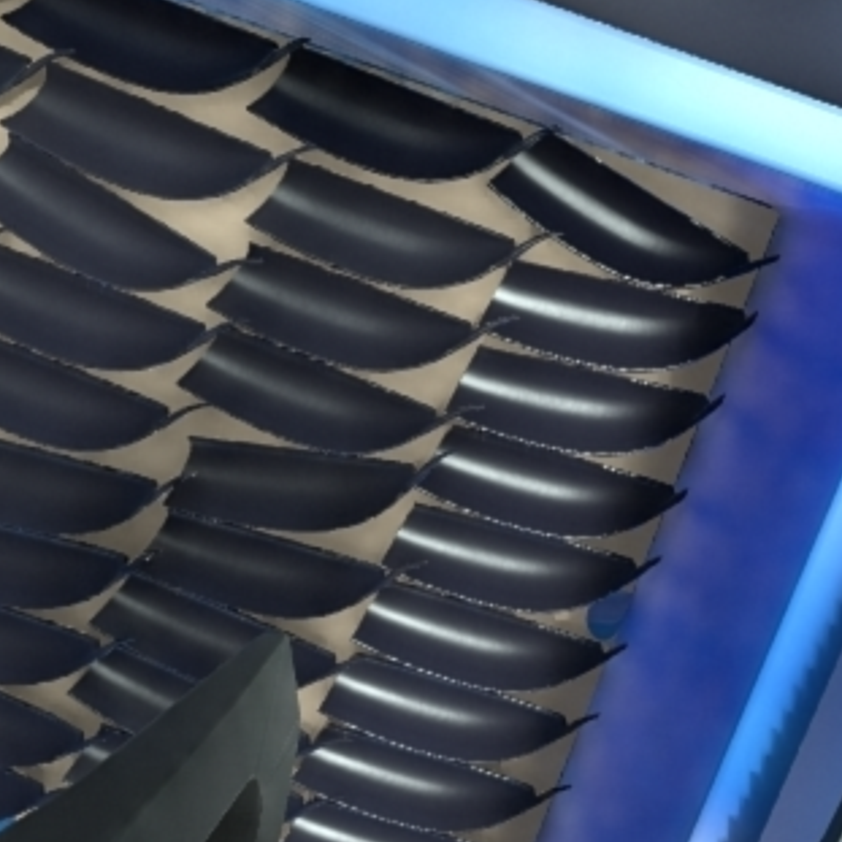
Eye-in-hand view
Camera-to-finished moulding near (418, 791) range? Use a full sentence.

By my estimate, the finished moulding near (418, 791) is 440 millimetres from the camera.

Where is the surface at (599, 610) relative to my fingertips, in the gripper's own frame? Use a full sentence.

The fingertips will meet the surface at (599, 610) after a gripper-frame move of 15 millimetres to the right, 212 millimetres down and 253 millimetres forward.

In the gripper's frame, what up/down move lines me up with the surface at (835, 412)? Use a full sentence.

The gripper's vertical error to the surface at (835, 412), expressed in its own frame, is 57 millimetres down.

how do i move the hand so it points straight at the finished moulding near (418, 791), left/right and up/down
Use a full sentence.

You point straight at the finished moulding near (418, 791) after moving 63 millimetres to the left and 289 millimetres down.

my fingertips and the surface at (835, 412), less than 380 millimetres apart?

yep

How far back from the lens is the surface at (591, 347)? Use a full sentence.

The surface at (591, 347) has a depth from the camera of 398 millimetres.

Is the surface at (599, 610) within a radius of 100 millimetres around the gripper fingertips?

nope

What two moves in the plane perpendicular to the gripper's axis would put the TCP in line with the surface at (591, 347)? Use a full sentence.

To line the gripper up with the surface at (591, 347) in its own frame, it should move 9 millimetres to the right and 96 millimetres down.

